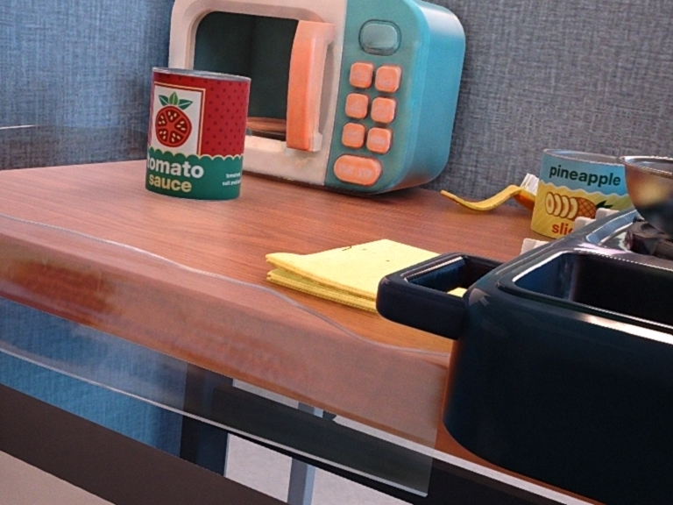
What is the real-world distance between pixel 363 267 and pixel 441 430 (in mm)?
109

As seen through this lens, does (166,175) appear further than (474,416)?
Yes

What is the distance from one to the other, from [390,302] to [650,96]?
1.510 ft

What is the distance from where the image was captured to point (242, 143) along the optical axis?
578mm

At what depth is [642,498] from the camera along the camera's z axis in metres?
0.219

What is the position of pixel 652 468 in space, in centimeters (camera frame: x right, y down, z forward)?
(8.0, 5.5, 21.7)

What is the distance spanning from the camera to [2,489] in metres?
0.190

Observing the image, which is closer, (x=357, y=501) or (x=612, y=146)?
(x=612, y=146)

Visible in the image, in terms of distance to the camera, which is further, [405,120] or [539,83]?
[539,83]

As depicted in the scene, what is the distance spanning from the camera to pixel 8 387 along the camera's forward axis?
0.265 meters

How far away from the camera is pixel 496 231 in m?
0.586

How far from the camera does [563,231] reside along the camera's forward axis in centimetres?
57.6

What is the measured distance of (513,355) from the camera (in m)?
0.231

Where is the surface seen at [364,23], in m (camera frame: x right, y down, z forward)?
(0.020, -0.169, 0.630)

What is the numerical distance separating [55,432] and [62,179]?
1.219 feet

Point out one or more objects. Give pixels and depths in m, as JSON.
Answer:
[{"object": "yellow brush", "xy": [532, 181], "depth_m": 0.665}, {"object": "red tomato sauce can", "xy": [187, 163], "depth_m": 0.556}]

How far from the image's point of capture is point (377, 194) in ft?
2.228

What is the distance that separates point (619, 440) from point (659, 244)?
0.476 ft
